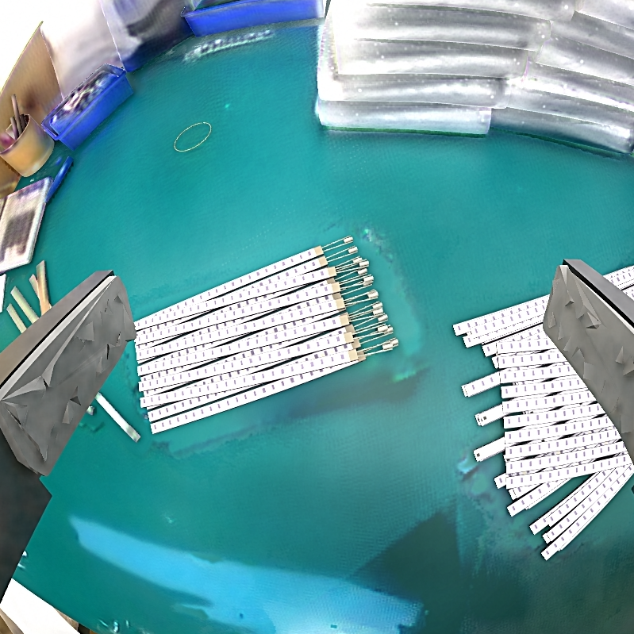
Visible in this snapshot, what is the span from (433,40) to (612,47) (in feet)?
0.62

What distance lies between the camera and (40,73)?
526 millimetres

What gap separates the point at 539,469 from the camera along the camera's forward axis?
0.942ft

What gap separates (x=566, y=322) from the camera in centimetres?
6.2

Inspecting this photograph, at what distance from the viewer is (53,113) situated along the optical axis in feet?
1.69

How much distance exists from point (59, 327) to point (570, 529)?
15.42 inches

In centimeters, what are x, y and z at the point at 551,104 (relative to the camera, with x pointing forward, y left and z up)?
(33.2, -26.2, 23.4)

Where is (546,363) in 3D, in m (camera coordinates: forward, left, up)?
(0.312, -0.210, -0.044)

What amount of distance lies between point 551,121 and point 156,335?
51.3cm

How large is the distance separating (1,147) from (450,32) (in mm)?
733

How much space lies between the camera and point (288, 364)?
1.172ft

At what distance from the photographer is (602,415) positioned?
0.29m

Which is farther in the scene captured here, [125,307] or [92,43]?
[92,43]

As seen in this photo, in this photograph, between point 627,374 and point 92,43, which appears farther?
point 92,43

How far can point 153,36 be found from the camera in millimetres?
540

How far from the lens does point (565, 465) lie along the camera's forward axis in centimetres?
28.2

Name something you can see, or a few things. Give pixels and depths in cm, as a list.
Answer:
- white strip [340,337]: 35.4 cm
- wrapped package [391,24]: 28.5 cm

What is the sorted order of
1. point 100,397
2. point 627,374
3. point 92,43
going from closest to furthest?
point 627,374 < point 100,397 < point 92,43
